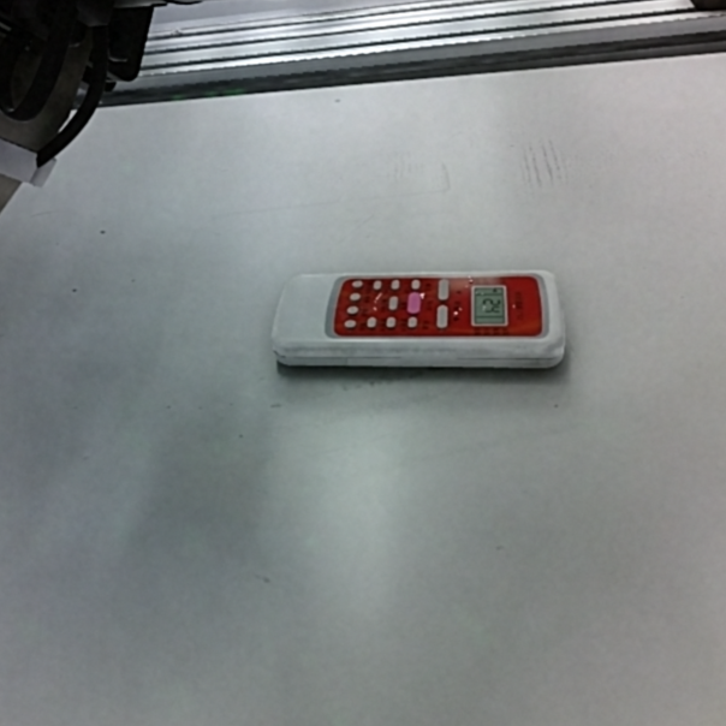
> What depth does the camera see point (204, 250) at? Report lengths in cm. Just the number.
41.8
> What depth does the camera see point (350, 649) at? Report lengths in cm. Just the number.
24.7
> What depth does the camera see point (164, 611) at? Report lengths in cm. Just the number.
26.2
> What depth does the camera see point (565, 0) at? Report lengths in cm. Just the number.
57.8
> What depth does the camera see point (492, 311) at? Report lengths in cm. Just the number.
33.3
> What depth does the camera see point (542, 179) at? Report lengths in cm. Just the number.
43.3
